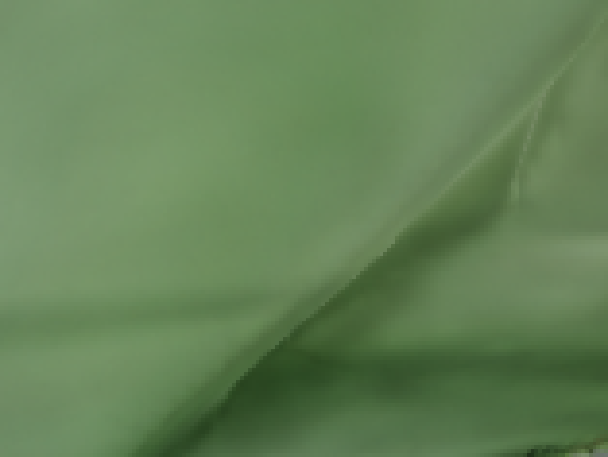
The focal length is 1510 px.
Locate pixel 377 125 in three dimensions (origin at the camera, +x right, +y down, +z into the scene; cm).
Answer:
(2.6, -3.6, 54.0)

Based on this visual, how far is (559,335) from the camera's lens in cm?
60.4

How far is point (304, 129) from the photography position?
54.3 centimetres

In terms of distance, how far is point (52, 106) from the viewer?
0.551m

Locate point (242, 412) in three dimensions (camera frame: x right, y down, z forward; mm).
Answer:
(-25, 74, 605)

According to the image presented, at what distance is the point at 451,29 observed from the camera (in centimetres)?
53.1

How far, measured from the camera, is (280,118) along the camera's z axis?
0.544m

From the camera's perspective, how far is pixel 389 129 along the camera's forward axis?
540 millimetres

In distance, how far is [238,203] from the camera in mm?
551

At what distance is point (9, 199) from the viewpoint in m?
0.558

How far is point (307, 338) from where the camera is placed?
608 mm
